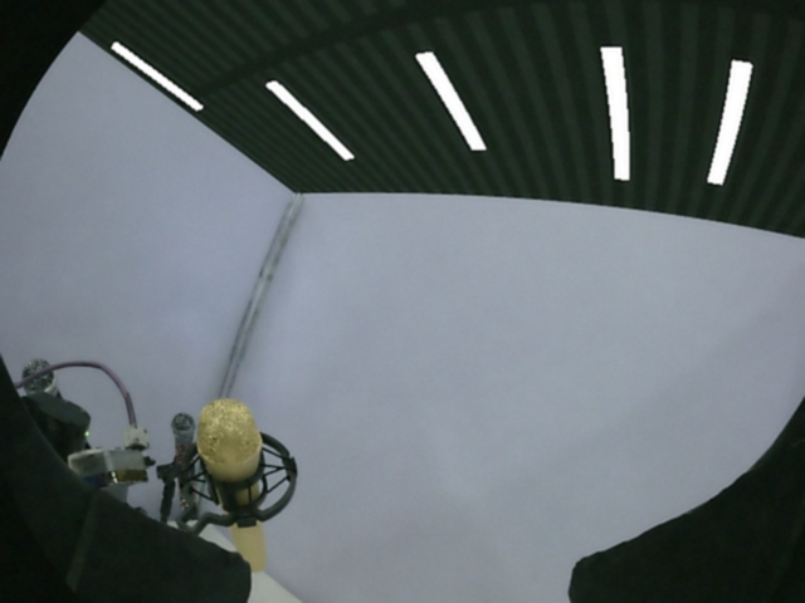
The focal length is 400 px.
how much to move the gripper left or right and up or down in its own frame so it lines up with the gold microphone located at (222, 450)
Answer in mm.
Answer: 124 to the left; 27 down
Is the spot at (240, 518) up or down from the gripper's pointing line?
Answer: down
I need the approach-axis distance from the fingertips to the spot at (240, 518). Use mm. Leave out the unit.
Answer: 156
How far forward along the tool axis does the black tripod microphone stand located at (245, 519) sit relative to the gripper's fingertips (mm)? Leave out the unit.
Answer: 156
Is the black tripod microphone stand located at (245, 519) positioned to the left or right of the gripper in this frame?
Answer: left
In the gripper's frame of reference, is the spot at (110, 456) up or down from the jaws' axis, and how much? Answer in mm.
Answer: 32 down
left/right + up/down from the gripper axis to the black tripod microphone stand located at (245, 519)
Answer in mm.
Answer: 114 to the left; 82 down
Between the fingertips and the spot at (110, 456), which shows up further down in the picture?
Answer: the fingertips
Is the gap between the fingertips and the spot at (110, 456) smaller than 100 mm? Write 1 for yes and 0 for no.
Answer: 0
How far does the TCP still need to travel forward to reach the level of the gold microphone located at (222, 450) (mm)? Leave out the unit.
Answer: 152
